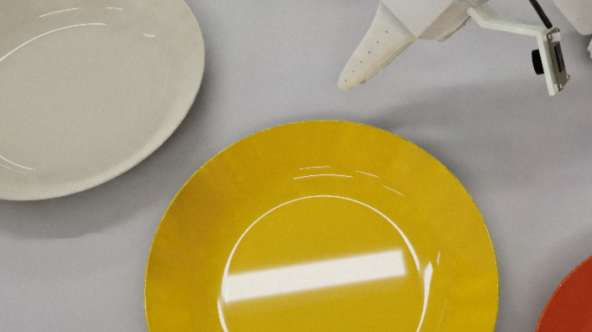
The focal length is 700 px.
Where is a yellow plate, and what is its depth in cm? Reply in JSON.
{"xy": [265, 323], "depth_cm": 41.0}
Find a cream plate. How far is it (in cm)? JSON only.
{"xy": [69, 48], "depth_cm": 52.9}
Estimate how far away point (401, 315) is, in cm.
41.1
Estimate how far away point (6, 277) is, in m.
0.433
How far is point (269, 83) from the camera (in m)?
0.510
